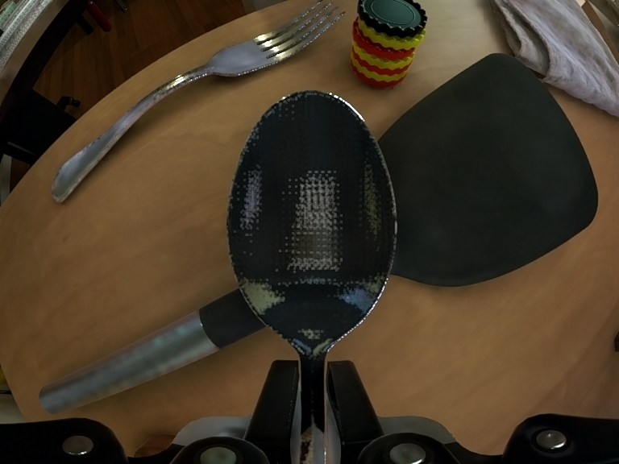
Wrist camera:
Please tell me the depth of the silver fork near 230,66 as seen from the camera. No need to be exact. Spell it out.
Five inches
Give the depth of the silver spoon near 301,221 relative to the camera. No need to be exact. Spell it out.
Three inches
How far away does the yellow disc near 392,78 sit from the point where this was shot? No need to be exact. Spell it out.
Five inches
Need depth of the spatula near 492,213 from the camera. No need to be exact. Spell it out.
Four inches
